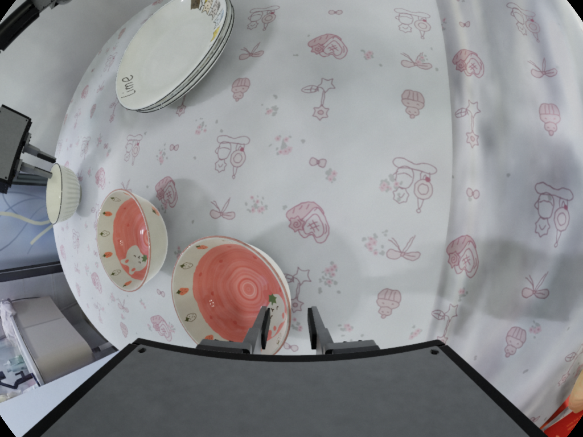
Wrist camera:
For point column 151, row 370 versus point column 460, row 84, closer to the camera is point column 151, row 370.
Judging by eye, the pink strawberry bowl located at column 130, row 256 is 0.29 m from the camera.
Between the white ribbed bowl located at column 60, row 195 and the white cartoon plate located at column 139, row 87, the more distant from the lens is the white ribbed bowl.
